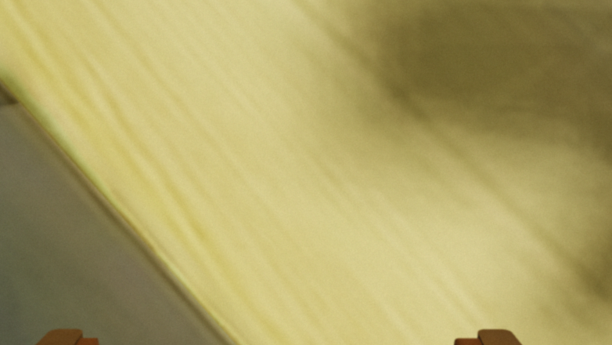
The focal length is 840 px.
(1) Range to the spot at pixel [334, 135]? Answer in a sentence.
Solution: The camera is separated from the spot at pixel [334, 135] by 212 millimetres.
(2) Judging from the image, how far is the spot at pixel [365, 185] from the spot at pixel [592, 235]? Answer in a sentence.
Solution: The vector from the spot at pixel [365, 185] to the spot at pixel [592, 235] has a length of 56 millimetres.
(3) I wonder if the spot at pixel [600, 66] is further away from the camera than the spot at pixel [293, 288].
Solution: no
